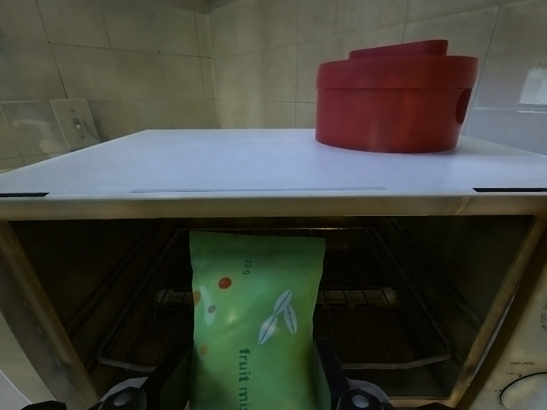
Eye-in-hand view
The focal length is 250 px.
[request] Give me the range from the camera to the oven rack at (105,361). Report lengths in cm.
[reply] The oven rack at (105,361) sits about 17.4 cm away.
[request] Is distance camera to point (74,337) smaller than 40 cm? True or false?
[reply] True.
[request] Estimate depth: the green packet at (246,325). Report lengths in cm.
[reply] About 10.6 cm from the camera.
